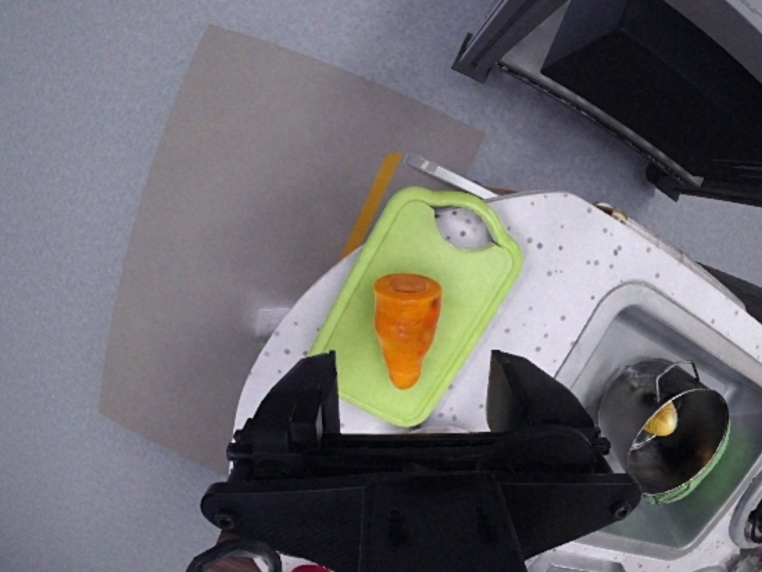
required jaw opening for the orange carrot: 27 millimeters
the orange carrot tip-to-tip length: 59 millimeters
